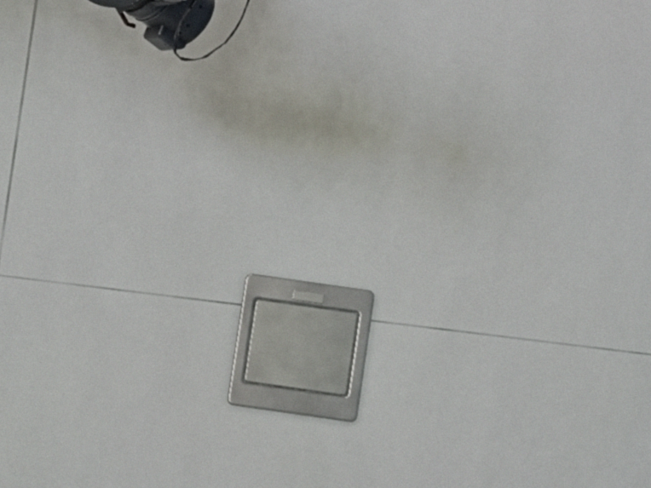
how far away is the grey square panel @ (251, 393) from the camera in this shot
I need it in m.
3.9 m from the camera.
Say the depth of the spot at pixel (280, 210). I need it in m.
It's about 4.0 m away.
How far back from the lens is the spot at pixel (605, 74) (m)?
Depth: 4.0 m.
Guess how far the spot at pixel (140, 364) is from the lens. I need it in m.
I'd estimate 4.0 m.
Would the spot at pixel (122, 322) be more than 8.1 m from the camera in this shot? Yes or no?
No
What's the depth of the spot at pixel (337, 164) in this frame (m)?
The spot at pixel (337, 164) sits about 4.0 m away.
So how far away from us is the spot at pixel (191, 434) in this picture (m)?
3.9 m from the camera.
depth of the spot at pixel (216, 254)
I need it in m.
4.0 m or so.
